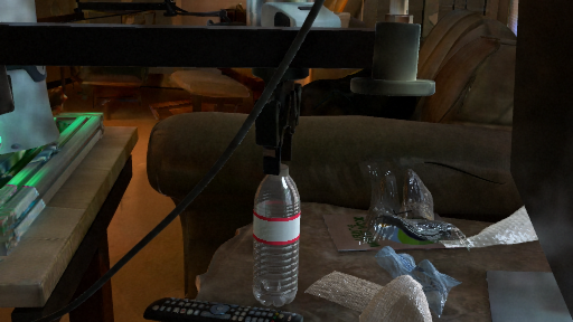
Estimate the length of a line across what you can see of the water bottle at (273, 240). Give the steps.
Actual size ~ 6.3 cm
Edge pixels: (252, 240), (298, 240)
Size in pixels = 298 - 252 = 46 px
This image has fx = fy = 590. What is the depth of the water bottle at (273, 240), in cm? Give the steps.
Distance from the camera = focal length * actual size / size in pixels = 590 * 6.3 / 46 = 80.8 cm
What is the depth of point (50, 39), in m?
0.306
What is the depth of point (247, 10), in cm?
71.6
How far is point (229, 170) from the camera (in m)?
1.247
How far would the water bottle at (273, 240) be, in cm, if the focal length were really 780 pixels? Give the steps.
Distance from the camera = focal length * actual size / size in pixels = 780 * 6.3 / 46 = 106.8 cm
